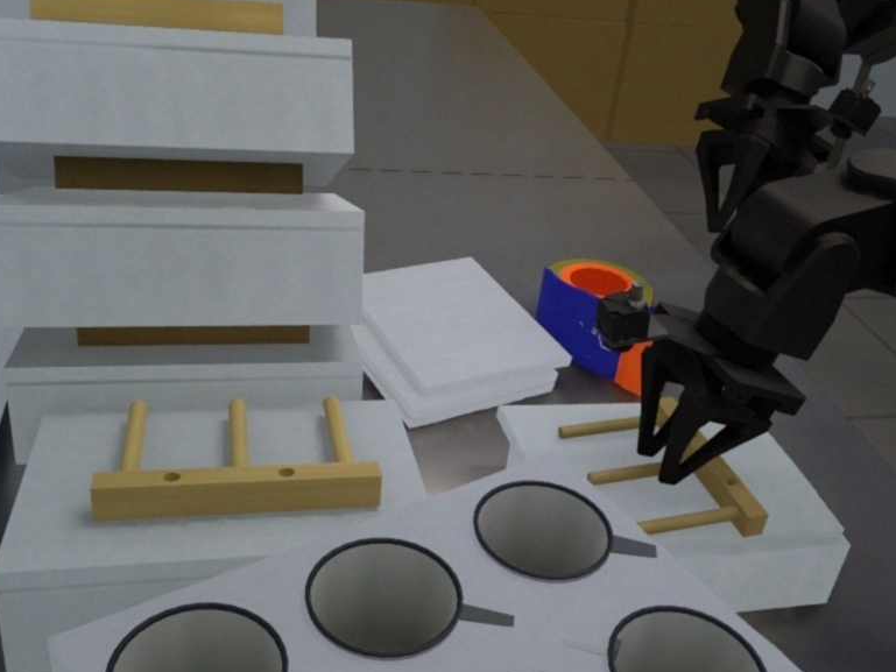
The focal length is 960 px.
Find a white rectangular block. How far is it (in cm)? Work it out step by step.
Position in the image: (295, 245)
Opposite edges: (171, 159), (171, 326)
Size in the image = 326 − 159 = 167 px
Physical size ≈ 9.5 cm
Distance = focal length × physical size / size in the image = 960 × 9.5 / 167 = 54.6 cm
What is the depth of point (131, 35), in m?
0.501
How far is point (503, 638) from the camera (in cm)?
31.0
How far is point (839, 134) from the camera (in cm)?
71.8
